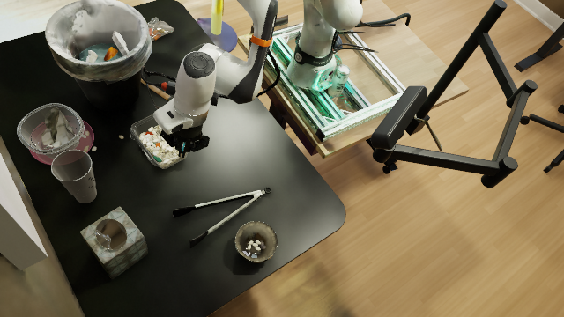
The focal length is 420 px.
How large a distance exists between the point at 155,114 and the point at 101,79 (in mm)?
331

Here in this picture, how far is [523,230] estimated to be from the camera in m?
2.281

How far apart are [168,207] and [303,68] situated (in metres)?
0.634

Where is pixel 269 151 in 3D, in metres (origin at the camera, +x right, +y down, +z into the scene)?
(-0.044, -0.023, 1.427)

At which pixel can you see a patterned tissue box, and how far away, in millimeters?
[109, 239], 1055 millimeters

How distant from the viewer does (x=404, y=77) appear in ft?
5.464

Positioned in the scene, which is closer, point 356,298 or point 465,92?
point 465,92

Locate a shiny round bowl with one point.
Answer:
(257, 232)

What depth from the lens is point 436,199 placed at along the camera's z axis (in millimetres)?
2292

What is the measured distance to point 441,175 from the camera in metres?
2.385

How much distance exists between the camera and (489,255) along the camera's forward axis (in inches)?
85.03

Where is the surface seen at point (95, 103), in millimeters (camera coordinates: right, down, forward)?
(-613, -181, 1368)

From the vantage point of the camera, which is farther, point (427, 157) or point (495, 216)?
point (495, 216)

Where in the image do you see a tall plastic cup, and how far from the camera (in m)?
(83, 186), 1.116 m

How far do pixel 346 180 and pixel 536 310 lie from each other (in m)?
1.115

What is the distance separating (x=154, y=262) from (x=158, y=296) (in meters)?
0.094

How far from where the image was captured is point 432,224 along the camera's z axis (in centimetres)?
220.3

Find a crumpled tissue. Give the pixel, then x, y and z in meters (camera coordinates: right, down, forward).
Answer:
(55, 137), at (-0.698, -0.064, 1.286)

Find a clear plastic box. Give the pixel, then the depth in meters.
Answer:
[150,121], 1.346 meters

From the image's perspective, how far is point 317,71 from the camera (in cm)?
141.1

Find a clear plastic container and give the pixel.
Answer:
(31, 123)

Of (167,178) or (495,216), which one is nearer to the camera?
(167,178)

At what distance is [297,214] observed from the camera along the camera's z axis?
4.324 ft
